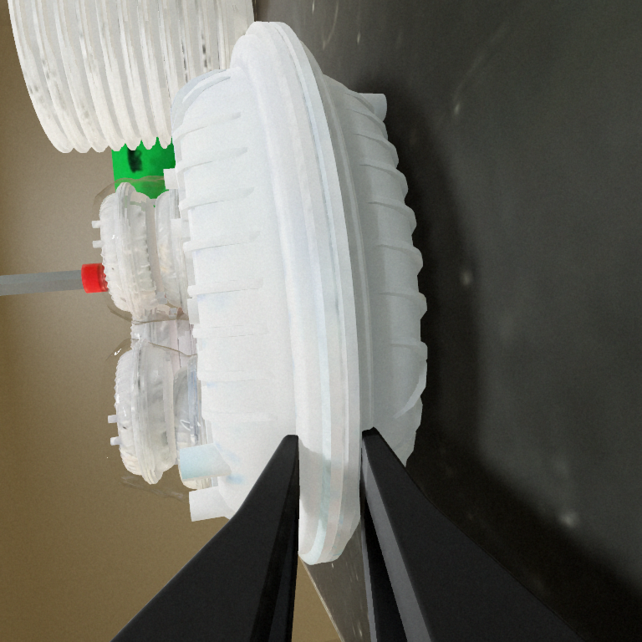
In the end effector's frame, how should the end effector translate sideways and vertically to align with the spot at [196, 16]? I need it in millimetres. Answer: left 100 mm and up 89 mm
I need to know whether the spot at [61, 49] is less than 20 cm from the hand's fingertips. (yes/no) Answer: no
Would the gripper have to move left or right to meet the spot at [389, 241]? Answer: right
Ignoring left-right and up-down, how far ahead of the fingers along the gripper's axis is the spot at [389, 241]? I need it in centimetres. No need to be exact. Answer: ~2 cm
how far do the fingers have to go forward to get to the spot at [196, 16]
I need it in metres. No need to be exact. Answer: ~0.38 m
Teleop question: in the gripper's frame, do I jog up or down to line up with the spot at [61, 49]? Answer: up
